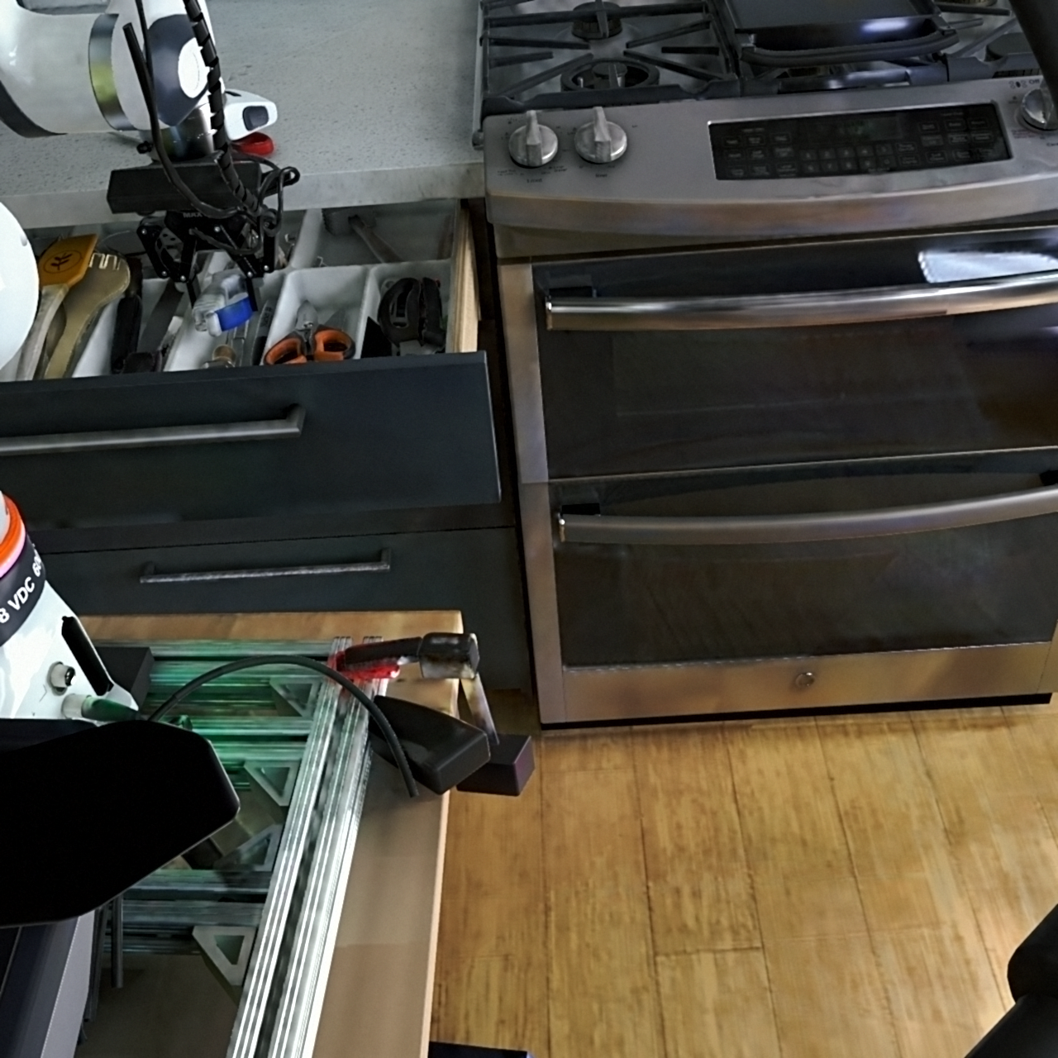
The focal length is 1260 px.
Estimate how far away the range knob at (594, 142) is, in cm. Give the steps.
Actual size ≈ 5.2 cm
Endpoints: (579, 157), (615, 124)
Size in the image = √((615 − 579)² + (157 − 124)²) = 49 px
Distance from the camera = focal length × actual size / size in the image = 1260 × 5.2 / 49 = 133.7 cm
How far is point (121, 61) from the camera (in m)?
1.038
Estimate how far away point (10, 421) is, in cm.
114.4
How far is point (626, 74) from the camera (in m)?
1.496
